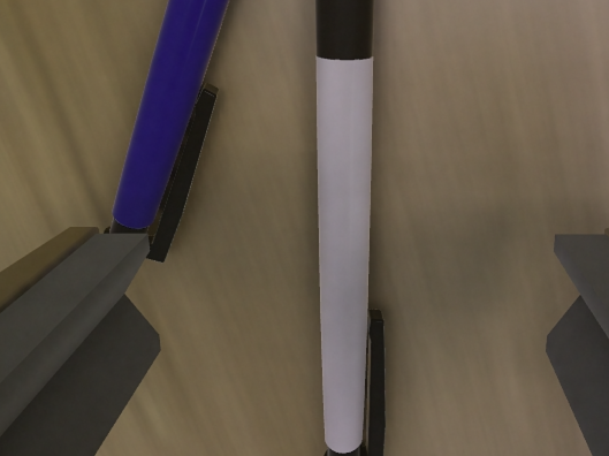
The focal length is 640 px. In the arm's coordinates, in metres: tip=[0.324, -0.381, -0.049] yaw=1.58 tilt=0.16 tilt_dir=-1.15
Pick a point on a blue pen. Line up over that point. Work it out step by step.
Blue pen: pixel (154, 145)
Going straight down, the gripper lands at: (377, 215)
Offset right in the image ≈ -0.040 m
Offset up in the image ≈ 0.015 m
Image right, in the arm's axes = (cos(yaw), sin(yaw)) = (cos(1.58), sin(1.58)) = (-0.009, 1.000)
Image up, in the arm's axes = (-sin(yaw), cos(yaw)) = (-1.000, -0.009)
Move = offset right × image right + offset up × image up = -0.040 × (-0.009, 1.000) + 0.015 × (-1.000, -0.009) = (-0.015, -0.040) m
New position = tip + move = (0.324, -0.381) + (-0.015, -0.040) = (0.309, -0.421) m
Distance to move = √((-0.015)² + (-0.040)²) = 0.043 m
Already lined up (within 0.02 m)? 0.043 ≥ 0.02, so no
